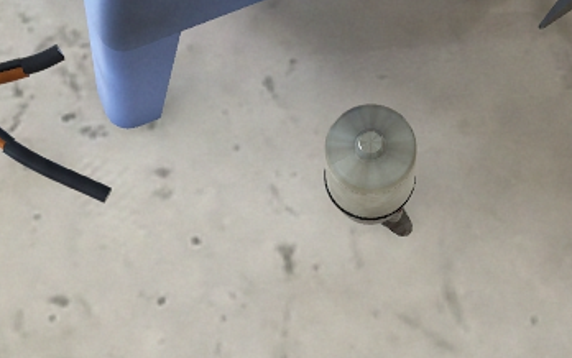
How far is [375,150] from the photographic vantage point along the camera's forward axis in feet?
4.036

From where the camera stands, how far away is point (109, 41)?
4.122 feet

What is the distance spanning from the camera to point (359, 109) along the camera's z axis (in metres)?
1.247

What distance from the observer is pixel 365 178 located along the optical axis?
48.57 inches

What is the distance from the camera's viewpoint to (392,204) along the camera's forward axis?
127.6 centimetres

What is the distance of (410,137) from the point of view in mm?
1240

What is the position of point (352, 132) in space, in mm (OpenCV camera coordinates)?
(42, -29, 1242)

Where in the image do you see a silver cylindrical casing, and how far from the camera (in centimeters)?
(385, 168), 123.5 centimeters

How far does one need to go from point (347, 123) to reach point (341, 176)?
3.4 cm

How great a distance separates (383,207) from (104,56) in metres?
0.207

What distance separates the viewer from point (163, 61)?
50.98 inches

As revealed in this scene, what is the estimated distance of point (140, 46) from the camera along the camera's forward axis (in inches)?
49.72

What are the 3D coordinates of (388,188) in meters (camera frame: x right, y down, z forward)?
(0.064, 0.006, 1.235)
